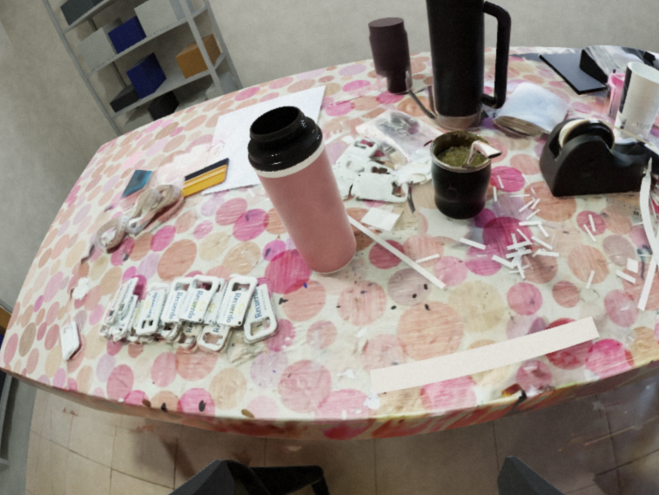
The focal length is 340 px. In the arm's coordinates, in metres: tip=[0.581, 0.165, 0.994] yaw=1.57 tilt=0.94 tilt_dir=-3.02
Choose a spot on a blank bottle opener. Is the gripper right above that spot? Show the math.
Blank bottle opener: pixel (372, 188)
Going straight down, the gripper lands at: (424, 465)
Gap right in the image ≈ -0.036 m
Gap up in the image ≈ 0.372 m
Image right, in the arm's axes = (cos(yaw), sin(yaw)) = (cos(1.57), sin(1.57)) = (0.001, 1.000)
Image up, in the arm's axes = (-sin(yaw), cos(yaw)) = (-1.000, 0.001)
Move = gap right * image right + gap up * image up = -0.036 * (0.001, 1.000) + 0.372 * (-1.000, 0.001) = (-0.372, -0.036) m
Goal = tip + move = (0.581, 0.165) + (-0.372, -0.036) = (0.209, 0.129) m
Length of the move = sqrt((-0.372)^2 + (-0.036)^2) = 0.374 m
Lined up (within 0.02 m)? 0.374 >= 0.02, so no
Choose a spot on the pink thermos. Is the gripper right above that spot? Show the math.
Pink thermos: pixel (297, 162)
Going straight down, the gripper lands at: (424, 465)
Gap right in the image ≈ -0.075 m
Gap up in the image ≈ 0.238 m
Image right, in the arm's axes = (cos(yaw), sin(yaw)) = (cos(1.57), sin(1.57)) = (0.001, 1.000)
Image up, in the arm's axes = (-sin(yaw), cos(yaw)) = (-1.000, 0.001)
Move = gap right * image right + gap up * image up = -0.075 * (0.001, 1.000) + 0.238 * (-1.000, 0.001) = (-0.238, -0.075) m
Goal = tip + move = (0.581, 0.165) + (-0.238, -0.075) = (0.343, 0.090) m
Length of the move = sqrt((-0.238)^2 + (-0.075)^2) = 0.250 m
Lined up (within 0.02 m)? 0.250 >= 0.02, so no
